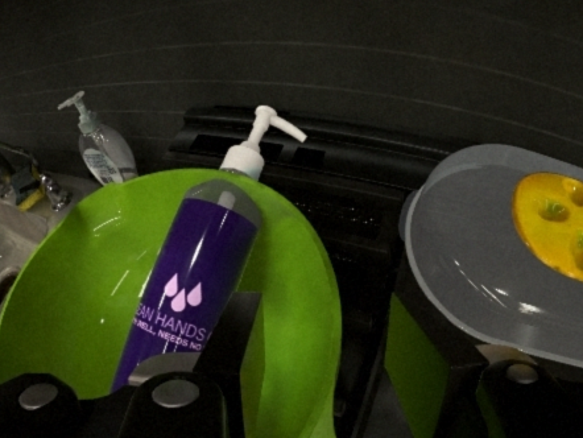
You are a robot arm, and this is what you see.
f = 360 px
Question: Order the spot at pixel (62, 315) and the grate @ (384, 205) by distance to the camera: which is closest? Use a full sentence.
Answer: Weighing the spot at pixel (62, 315) against the grate @ (384, 205) for camera distance, the nearer is the spot at pixel (62, 315).

Question: As seen in the photo, which lies farther from the camera: the spot at pixel (135, 182) or the spot at pixel (176, 53)? Use a full sentence.
Answer: Depth comparison of the spot at pixel (135, 182) and the spot at pixel (176, 53): the farther is the spot at pixel (176, 53).

Question: How far are the grate @ (384, 205) and the spot at pixel (62, 315) from each other? Use a full sentence.
Answer: The Euclidean distance from the grate @ (384, 205) to the spot at pixel (62, 315) measures 258 millimetres.

Question: From the spot at pixel (100, 337), how far is the spot at pixel (135, 182)? Use a full sentence.
Answer: distance from the spot at pixel (100, 337) to the spot at pixel (135, 182) is roughly 107 millimetres

Question: I'm wondering how far the spot at pixel (58, 158) is from the spot at pixel (176, 53). Use a full sentence.
Answer: The 3D distance between the spot at pixel (176, 53) and the spot at pixel (58, 158) comes to 417 millimetres.

Question: What distance is the spot at pixel (58, 158) from the camera at? Use a full sentence.
Answer: From the viewpoint of this photo, the spot at pixel (58, 158) is 605 millimetres away.

Question: What depth does the camera see the spot at pixel (530, 28) at? Use a full sentence.
Answer: From the viewpoint of this photo, the spot at pixel (530, 28) is 211 millimetres away.

